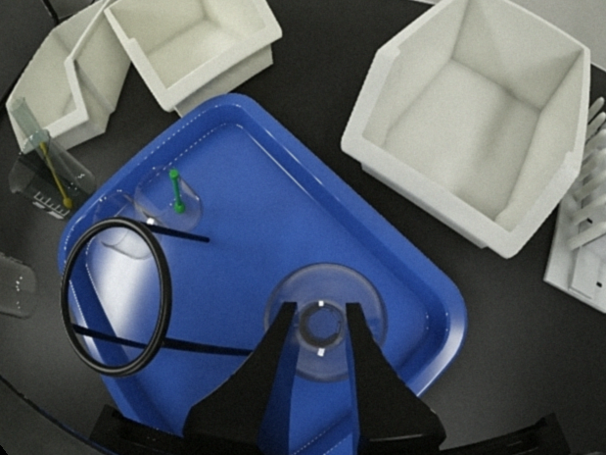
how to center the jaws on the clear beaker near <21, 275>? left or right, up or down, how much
Left by 365 mm, down by 61 mm
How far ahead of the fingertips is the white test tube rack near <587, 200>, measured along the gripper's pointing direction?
Around 129 mm
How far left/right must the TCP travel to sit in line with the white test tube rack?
Right by 286 mm
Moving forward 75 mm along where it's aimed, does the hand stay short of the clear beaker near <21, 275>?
No
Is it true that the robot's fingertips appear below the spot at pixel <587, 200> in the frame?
Yes
